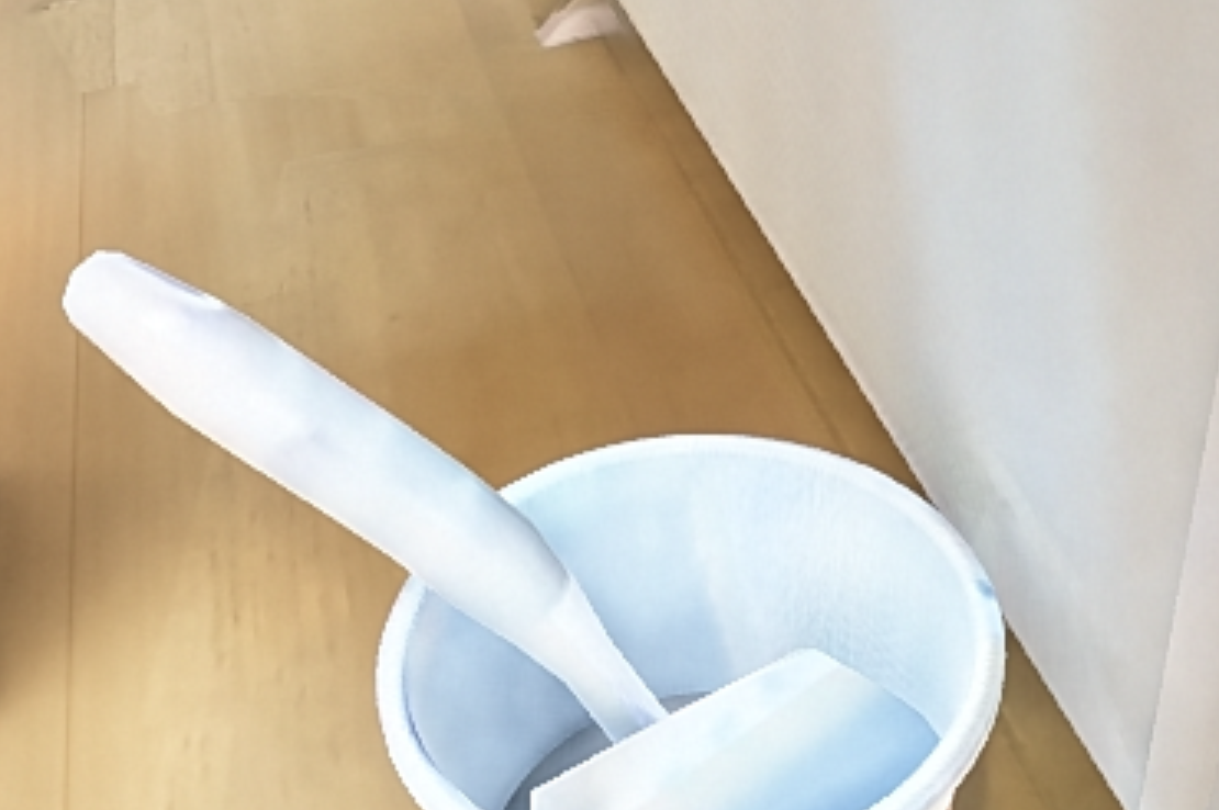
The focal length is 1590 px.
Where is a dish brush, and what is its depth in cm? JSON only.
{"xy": [205, 360], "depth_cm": 29.9}
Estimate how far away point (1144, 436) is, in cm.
27.5
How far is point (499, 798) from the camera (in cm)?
39.8
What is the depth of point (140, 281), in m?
0.296
